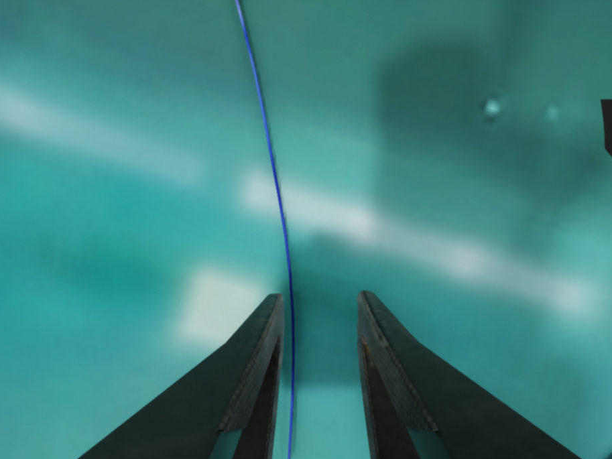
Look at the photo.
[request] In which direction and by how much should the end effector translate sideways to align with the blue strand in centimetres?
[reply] 3.4 cm left
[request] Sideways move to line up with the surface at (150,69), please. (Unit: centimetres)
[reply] 7.4 cm left
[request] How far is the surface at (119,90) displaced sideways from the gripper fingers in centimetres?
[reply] 8.8 cm left
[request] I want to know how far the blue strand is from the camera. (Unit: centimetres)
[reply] 12.0 cm
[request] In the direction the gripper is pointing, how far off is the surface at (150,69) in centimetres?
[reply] 7.4 cm
